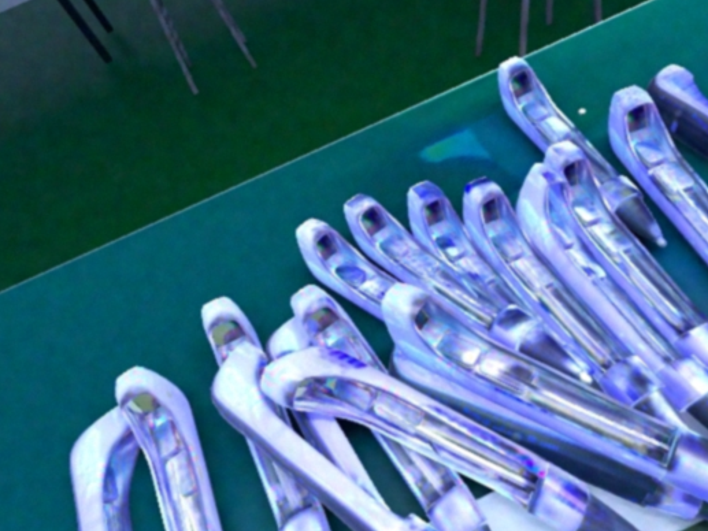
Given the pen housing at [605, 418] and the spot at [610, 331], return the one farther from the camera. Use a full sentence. Seen from the camera, of the pen housing at [605, 418] and the spot at [610, 331] the further one is the spot at [610, 331].
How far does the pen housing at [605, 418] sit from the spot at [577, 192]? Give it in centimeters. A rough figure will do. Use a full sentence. Measured point to point, the spot at [577, 192] and the pen housing at [605, 418] are 15 centimetres apart.
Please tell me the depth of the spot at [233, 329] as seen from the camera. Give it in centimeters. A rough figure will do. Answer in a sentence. The distance from the camera to the spot at [233, 329] comes out to 29 centimetres.
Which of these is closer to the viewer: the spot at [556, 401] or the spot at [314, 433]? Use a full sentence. Of the spot at [556, 401] and the spot at [314, 433], the camera is closer to the spot at [556, 401].
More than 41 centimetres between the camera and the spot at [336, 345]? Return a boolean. False
